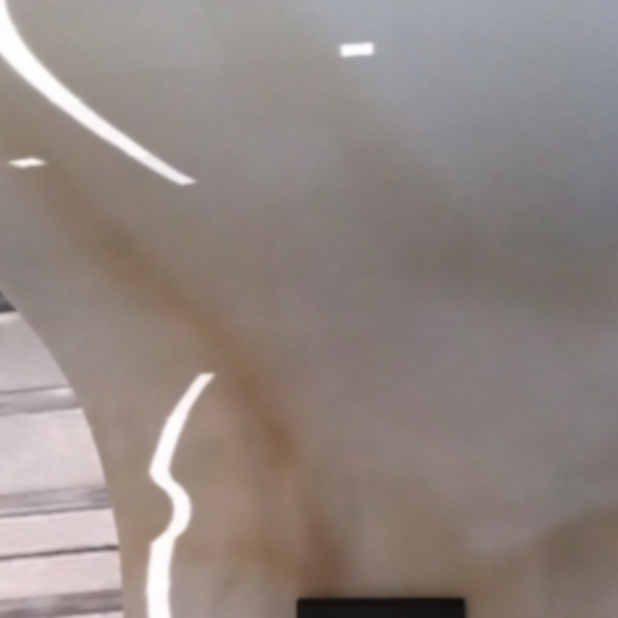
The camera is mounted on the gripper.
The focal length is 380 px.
Question: From the camera's viewpoint, is the spot at pixel (274, 597) closer in than the spot at pixel (407, 156)?
Answer: no

Question: From the camera's viewpoint, is the spot at pixel (29, 394) closer in than the spot at pixel (223, 236)?
Answer: no

Question: From the camera's viewpoint, is the spot at pixel (322, 128) closer in than the spot at pixel (525, 452)?
Answer: yes

Question: Let me check the distance from the spot at pixel (322, 128) to the spot at pixel (274, 597). Answer in centimetres. No need to be exact. Digits only.
Answer: 16

Question: Please compute the straight-line distance between the spot at pixel (407, 156) and the spot at pixel (58, 138). Answer in centimetres. No need to be exact. Digits only.
Answer: 8

Question: 7.5 centimetres — is the spot at pixel (58, 138) closer than that to the camera?
Answer: no

